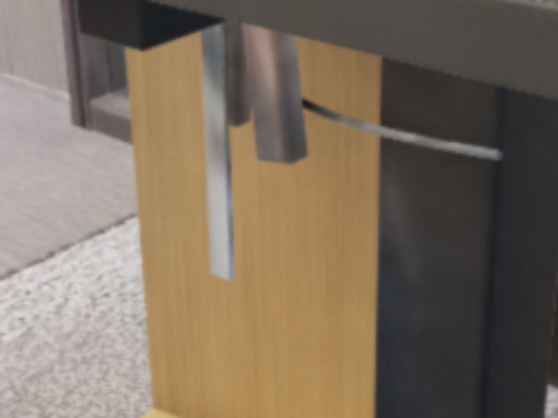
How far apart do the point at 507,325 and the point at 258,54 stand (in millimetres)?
221

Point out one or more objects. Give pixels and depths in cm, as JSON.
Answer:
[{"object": "clamp", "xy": [232, 63], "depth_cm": 70.0}]

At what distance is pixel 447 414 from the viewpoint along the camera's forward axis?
78.0 cm

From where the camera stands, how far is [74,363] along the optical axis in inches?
60.67

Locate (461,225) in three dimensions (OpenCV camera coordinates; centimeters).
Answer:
(10.0, 0.9, 72.3)

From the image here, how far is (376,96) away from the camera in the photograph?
112.5 centimetres

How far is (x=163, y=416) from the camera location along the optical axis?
55.41 inches

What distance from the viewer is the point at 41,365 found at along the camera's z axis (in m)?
1.538

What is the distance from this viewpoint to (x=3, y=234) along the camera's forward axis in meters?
1.855

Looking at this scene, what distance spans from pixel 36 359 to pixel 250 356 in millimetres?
358

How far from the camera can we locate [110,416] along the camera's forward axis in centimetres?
144.1

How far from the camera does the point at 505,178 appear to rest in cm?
70.4

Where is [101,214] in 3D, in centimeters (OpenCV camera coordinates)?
(-26.9, 0.8, 190.5)
